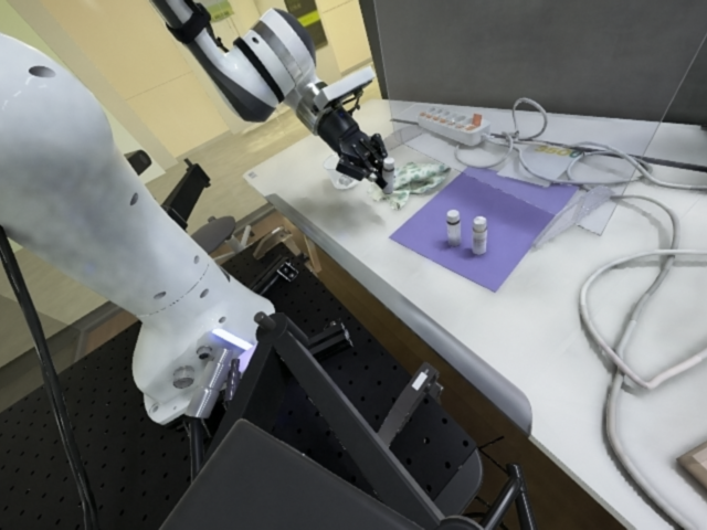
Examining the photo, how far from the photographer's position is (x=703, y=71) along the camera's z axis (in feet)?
1.611

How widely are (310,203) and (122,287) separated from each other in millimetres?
578

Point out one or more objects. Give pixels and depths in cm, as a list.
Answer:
- green patterned cloth (433,173): 65.2 cm

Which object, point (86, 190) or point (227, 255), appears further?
point (227, 255)

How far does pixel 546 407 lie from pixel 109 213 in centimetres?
50.7

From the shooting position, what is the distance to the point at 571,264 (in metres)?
0.409

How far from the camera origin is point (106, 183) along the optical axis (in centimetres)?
23.3

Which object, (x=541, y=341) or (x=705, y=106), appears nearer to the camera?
(x=541, y=341)

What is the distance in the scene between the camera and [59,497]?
1.380 ft

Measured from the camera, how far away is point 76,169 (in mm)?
201

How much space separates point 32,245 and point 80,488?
247 mm

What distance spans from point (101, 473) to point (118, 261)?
374mm

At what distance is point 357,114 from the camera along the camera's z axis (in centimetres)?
123.9

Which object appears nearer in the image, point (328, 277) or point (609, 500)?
point (609, 500)

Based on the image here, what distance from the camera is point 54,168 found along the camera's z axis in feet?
0.626

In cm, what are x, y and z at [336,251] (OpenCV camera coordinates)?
(-3.4, -3.4, 63.9)

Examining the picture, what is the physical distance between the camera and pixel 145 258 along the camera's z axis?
29.4 centimetres

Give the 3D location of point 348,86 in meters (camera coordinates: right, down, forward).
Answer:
(-0.003, -0.315, 0.464)
